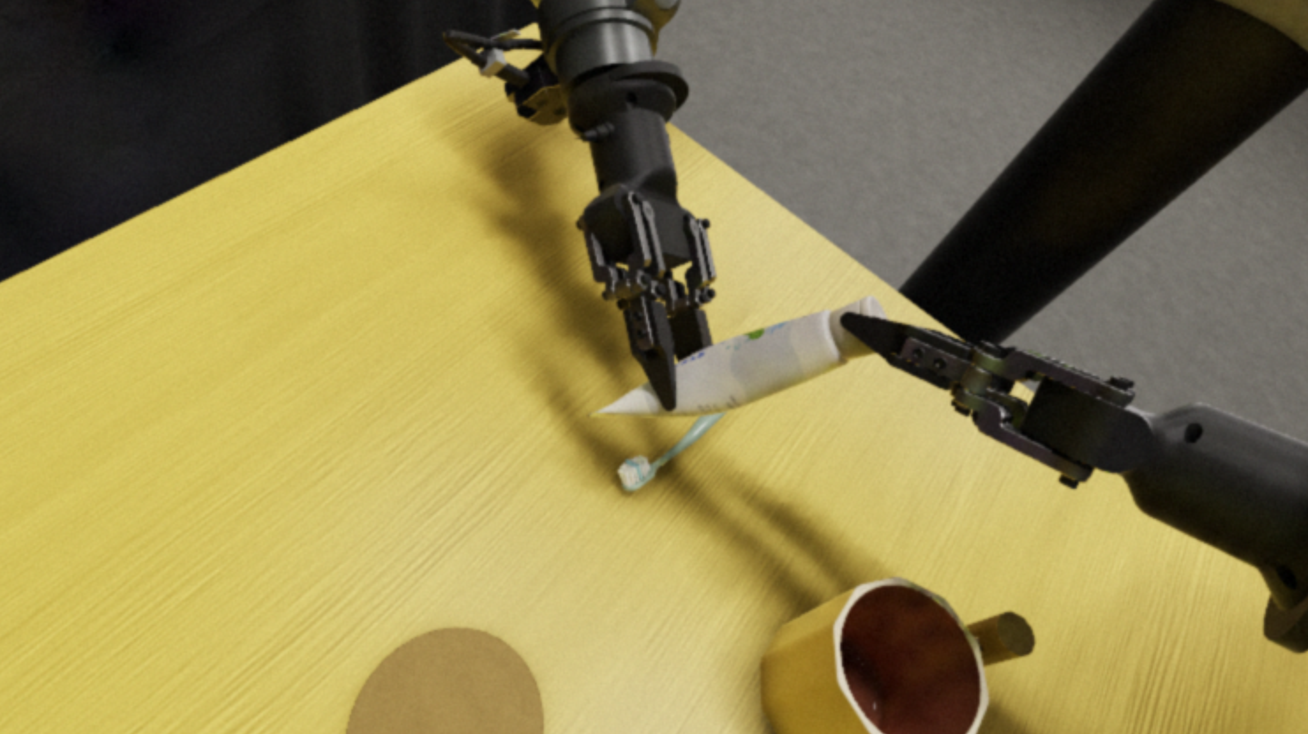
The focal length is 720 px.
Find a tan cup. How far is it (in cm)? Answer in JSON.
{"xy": [864, 704], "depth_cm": 43.2}
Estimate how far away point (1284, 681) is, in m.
0.509
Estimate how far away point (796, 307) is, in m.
0.601
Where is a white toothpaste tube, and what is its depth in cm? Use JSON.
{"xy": [798, 339], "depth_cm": 36.0}
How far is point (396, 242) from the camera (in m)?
0.547
